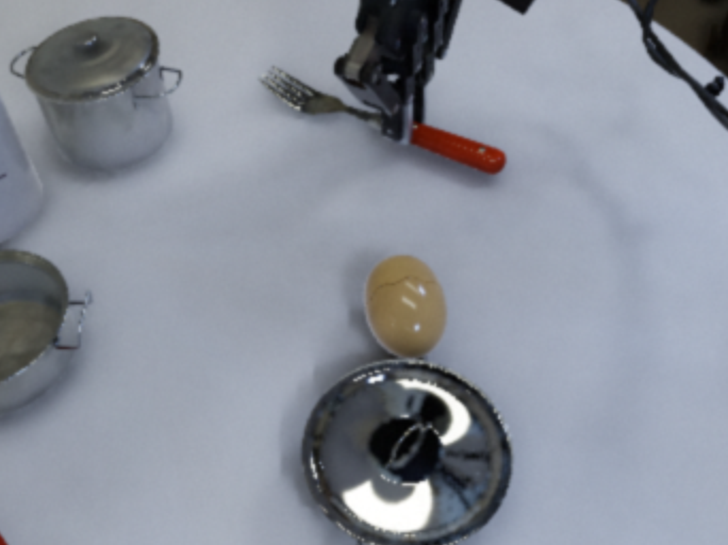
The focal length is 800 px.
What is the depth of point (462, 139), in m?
0.541
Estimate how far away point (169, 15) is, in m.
0.710
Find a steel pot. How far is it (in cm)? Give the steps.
Location: (86, 130)
Opposite edges: (49, 131), (170, 102)
Size in the image = √((170 − 49)² + (131 − 102)²) = 124 px
Actual size ≈ 8.8 cm
Distance = focal length × actual size ÷ size in the image = 800 × 8.8 ÷ 124 = 56.8 cm
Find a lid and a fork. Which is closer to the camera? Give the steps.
Lid: pixel (371, 456), depth ≈ 38.5 cm
Fork: pixel (422, 135), depth ≈ 54.9 cm
Compare the depths: 38.5 < 54.9
Answer: lid
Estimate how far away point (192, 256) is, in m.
0.519
